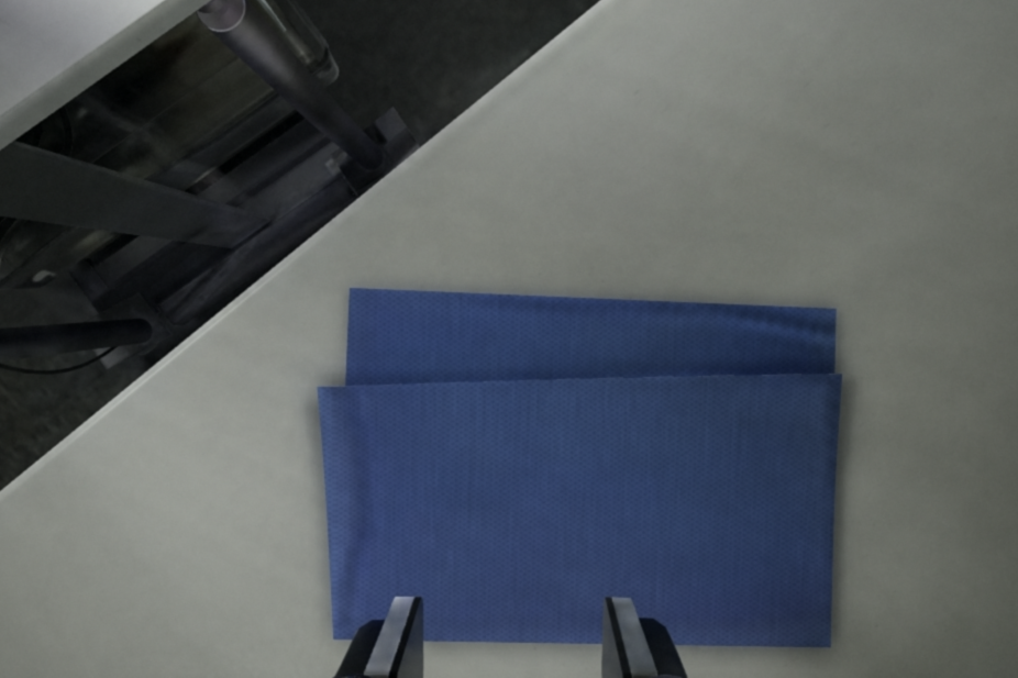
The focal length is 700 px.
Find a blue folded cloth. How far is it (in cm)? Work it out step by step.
Position in the image: (460, 510)
Opposite edges: (323, 463), (835, 475)
Size in pixels = sqrt((835 - 323)^2 + (475 - 463)^2) = 512 px
Real size: about 20.0 cm
Distance from the camera = focal length * real size / size in pixels = 700 * 20.0 / 512 = 27.3 cm
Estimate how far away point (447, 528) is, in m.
0.273
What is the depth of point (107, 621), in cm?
27.7
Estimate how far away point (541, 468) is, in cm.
27.2
